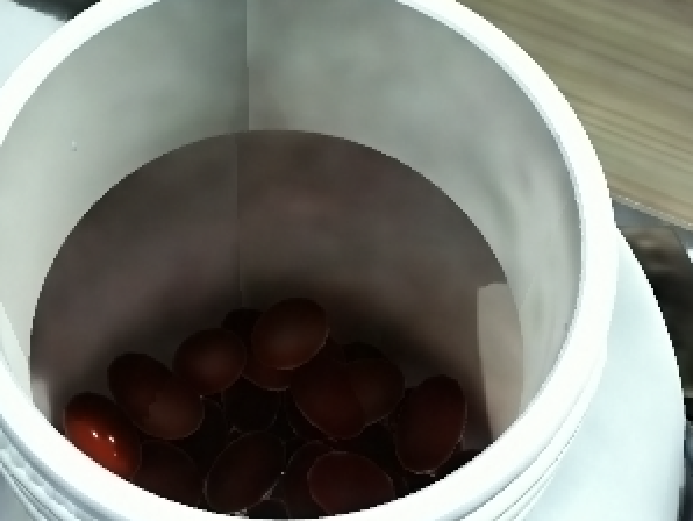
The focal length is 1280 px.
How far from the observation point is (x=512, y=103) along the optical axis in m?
0.072

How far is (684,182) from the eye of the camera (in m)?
0.190

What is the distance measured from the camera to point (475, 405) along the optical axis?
14.0 centimetres

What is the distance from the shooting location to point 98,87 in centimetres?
7.4

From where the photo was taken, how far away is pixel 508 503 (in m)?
0.062

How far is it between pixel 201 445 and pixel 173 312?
0.016 meters

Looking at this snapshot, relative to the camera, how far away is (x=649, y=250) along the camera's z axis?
0.349 ft

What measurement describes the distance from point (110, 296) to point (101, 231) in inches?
0.54

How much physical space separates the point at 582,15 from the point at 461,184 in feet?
0.300

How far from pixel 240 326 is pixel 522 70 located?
7.4 cm

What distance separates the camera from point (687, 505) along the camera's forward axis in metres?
0.086

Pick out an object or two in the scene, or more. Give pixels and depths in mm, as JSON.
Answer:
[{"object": "softgel", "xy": [387, 394], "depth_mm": 138}]

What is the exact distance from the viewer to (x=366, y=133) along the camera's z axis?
86mm

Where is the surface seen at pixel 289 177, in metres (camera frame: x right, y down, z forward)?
(-0.005, -0.008, 0.117)

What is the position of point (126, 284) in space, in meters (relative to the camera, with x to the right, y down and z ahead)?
(-0.022, 0.002, 0.127)
